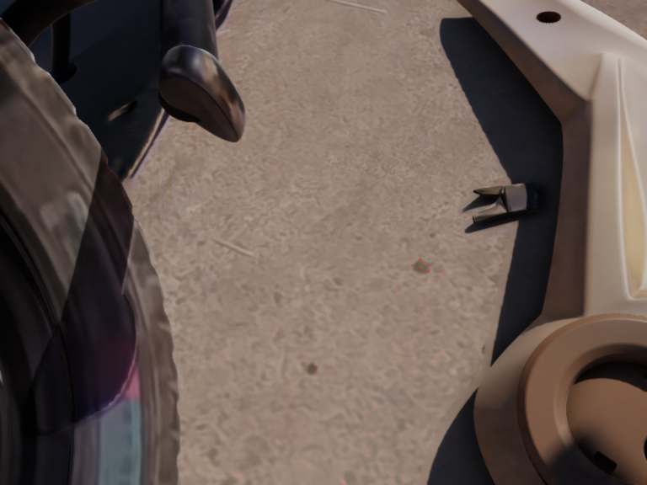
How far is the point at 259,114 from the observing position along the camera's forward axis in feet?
1.429

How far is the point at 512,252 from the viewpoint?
0.972ft

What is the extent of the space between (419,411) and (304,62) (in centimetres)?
33.9

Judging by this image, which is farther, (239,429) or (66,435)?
(239,429)

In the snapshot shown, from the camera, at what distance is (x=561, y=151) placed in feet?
1.083

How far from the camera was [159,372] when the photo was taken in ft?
0.756

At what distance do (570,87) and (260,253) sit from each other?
23.1 cm

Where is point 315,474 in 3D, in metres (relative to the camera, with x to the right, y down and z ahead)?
(-0.004, 0.120, 0.252)

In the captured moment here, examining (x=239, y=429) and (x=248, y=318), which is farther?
(x=248, y=318)

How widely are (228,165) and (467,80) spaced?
207mm

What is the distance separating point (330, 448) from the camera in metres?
0.258

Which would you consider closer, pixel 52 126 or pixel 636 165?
pixel 52 126

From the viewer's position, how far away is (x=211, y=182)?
40.1 centimetres

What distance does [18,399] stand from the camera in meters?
0.197

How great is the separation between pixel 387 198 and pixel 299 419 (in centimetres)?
16.1

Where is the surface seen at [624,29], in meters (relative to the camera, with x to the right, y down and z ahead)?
(0.209, -0.148, 0.338)

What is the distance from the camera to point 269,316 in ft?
1.031
